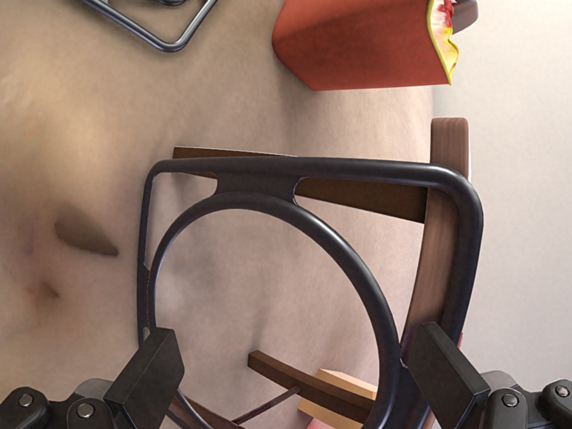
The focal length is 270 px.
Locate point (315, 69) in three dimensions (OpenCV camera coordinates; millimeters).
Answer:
(53, -259, 425)

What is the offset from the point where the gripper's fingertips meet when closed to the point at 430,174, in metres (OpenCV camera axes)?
(0.077, -0.070, 0.039)

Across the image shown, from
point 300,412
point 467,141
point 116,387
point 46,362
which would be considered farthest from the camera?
point 300,412

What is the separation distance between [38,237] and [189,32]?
30.2 centimetres

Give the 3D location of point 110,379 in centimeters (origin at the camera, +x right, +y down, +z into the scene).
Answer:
(-23.0, 21.6, 24.7)

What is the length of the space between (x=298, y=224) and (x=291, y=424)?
756mm

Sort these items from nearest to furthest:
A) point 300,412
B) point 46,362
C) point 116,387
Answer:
1. point 116,387
2. point 46,362
3. point 300,412

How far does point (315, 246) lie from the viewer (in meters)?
0.575

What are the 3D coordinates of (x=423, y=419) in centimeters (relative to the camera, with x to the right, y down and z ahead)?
(8.9, 13.3, 12.0)

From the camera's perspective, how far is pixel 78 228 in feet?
0.733

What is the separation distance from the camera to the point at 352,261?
15.5 cm

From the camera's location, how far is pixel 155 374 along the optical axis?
2.43 inches

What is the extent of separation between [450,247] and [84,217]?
32.6 cm

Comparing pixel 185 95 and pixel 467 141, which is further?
pixel 185 95

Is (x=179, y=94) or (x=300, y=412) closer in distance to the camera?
(x=179, y=94)

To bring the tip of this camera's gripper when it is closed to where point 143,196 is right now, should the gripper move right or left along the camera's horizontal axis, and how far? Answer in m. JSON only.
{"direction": "left", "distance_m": 0.167}

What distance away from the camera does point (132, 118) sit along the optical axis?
0.256 m

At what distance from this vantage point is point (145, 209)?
27.4cm

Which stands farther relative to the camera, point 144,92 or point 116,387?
point 144,92

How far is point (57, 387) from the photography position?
188 millimetres

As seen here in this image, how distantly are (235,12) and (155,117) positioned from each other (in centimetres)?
23.1

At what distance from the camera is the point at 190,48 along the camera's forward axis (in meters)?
0.296

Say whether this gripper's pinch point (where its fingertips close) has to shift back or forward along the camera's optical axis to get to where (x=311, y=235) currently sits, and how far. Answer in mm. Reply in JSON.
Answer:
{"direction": "forward", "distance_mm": 75}

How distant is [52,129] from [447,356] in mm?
337

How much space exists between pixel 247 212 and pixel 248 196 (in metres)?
0.219

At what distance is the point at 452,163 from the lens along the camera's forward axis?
0.442 feet

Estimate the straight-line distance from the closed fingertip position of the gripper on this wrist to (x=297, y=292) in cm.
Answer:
46.4
